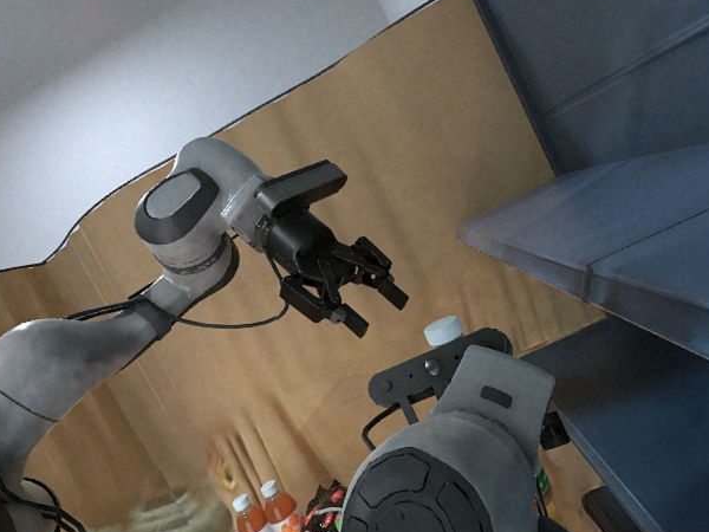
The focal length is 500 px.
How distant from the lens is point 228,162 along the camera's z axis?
2.079 feet

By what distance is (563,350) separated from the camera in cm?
125.7

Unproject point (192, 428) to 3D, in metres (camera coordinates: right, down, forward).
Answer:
(-0.545, 0.544, 1.662)

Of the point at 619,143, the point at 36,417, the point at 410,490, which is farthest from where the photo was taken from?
the point at 619,143

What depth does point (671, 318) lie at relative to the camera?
30.1 centimetres

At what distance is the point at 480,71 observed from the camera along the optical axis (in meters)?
1.26

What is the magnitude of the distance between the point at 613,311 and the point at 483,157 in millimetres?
983

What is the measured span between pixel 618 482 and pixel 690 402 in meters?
0.21

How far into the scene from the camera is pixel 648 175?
675mm

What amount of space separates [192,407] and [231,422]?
5.70 inches

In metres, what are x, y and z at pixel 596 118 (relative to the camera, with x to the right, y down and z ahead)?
(0.465, -0.284, 0.966)

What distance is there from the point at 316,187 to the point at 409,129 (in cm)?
80.6

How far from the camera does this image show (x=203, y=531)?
1954mm

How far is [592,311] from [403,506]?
124.2cm

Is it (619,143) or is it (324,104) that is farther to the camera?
(324,104)

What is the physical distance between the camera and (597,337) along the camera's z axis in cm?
123.6

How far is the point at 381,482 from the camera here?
0.730 ft

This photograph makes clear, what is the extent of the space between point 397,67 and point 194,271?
87.4cm

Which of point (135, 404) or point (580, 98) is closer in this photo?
point (580, 98)

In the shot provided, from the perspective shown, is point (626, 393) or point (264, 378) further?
point (264, 378)

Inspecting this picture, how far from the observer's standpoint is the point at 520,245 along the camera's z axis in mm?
638

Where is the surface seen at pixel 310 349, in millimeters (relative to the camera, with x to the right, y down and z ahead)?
(-131, 244, 1463)

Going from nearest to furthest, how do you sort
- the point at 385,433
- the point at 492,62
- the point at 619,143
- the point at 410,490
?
the point at 410,490, the point at 619,143, the point at 492,62, the point at 385,433
